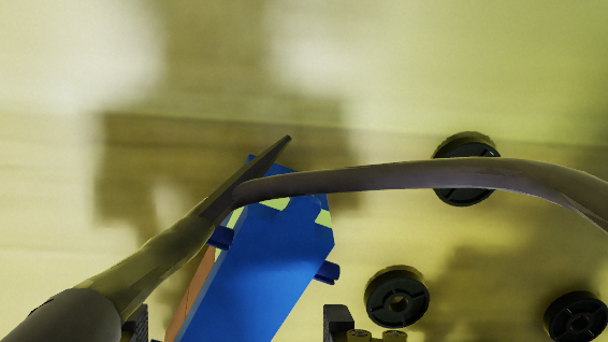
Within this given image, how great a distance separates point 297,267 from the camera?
7.34 inches

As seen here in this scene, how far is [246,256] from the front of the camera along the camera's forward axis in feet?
0.60

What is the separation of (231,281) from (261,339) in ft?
0.10

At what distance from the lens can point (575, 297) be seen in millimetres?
253

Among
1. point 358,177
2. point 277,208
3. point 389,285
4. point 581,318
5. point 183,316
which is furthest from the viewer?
point 581,318

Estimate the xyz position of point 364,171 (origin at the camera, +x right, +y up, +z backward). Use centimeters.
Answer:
(0.7, 0.0, -6.9)

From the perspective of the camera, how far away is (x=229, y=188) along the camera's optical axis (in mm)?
76

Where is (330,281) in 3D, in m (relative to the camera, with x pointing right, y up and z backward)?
(0.009, -0.037, -0.193)

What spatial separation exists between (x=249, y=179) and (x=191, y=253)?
14mm

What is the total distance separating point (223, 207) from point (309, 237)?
106 mm

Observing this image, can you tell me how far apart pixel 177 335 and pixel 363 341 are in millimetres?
83

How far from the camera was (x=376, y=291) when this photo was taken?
23.5 centimetres

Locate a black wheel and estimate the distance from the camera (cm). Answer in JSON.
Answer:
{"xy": [592, 312], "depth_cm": 25.5}

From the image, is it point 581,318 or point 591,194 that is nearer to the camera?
point 591,194

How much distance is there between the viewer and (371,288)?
0.779 feet

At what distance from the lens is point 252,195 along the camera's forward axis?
2.98 inches

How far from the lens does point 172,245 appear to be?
0.214 ft

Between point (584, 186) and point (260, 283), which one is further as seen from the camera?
point (260, 283)
